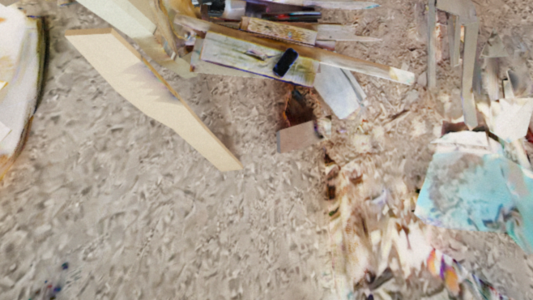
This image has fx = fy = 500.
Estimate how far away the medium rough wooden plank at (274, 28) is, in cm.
197.5
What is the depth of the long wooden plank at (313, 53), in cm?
195.7
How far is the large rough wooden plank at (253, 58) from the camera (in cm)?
193.6
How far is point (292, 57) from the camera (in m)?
1.920
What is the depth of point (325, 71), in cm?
274.9
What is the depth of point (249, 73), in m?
1.987
